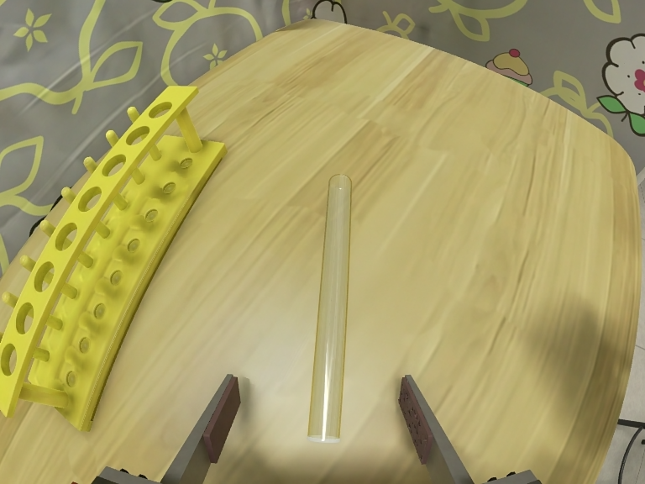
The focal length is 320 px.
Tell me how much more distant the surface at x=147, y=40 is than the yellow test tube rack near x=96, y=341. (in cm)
10.4 centimetres
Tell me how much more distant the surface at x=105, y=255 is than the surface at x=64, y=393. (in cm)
6.4 centimetres
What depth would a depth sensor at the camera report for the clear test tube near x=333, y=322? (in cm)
19.1 centimetres
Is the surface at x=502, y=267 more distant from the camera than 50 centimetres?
No
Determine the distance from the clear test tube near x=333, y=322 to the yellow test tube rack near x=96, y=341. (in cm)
18.5 centimetres
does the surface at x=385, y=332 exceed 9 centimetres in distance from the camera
Yes
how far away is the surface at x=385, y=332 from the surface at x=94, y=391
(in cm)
22.2 centimetres
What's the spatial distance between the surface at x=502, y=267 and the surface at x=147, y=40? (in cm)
46.0 centimetres
